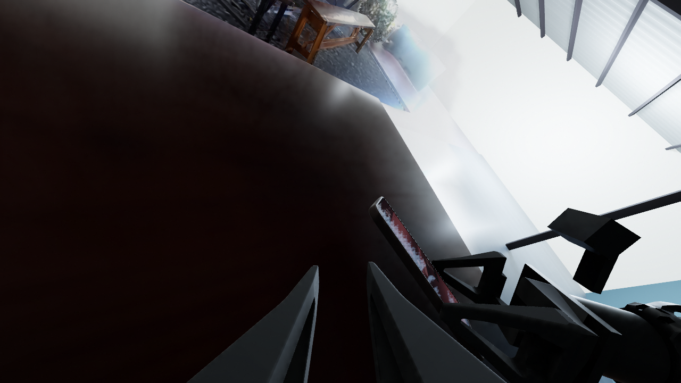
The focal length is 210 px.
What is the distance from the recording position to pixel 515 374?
0.15 metres

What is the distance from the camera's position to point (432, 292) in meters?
0.18

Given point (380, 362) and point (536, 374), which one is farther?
point (536, 374)

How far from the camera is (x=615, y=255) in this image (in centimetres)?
15.5

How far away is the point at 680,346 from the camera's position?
0.15 metres

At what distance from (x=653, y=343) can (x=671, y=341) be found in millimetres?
12

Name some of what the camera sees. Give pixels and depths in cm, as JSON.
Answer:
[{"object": "smartphone", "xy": [415, 265], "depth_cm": 18.2}]

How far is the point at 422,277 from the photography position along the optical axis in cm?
18.1

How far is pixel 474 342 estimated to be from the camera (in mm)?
167

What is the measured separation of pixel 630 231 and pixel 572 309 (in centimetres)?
7.1

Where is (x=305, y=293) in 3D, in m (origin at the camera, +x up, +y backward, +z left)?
(-0.039, -0.078, 0.013)

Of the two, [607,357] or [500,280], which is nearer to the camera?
[607,357]

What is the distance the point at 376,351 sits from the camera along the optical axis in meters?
0.08

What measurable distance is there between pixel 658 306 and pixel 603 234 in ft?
0.32

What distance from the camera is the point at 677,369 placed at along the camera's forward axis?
0.485 feet

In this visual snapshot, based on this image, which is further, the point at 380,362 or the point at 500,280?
the point at 500,280

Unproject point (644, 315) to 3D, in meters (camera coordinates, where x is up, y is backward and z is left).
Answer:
(-0.104, -0.172, -0.253)

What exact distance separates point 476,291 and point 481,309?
0.335 feet
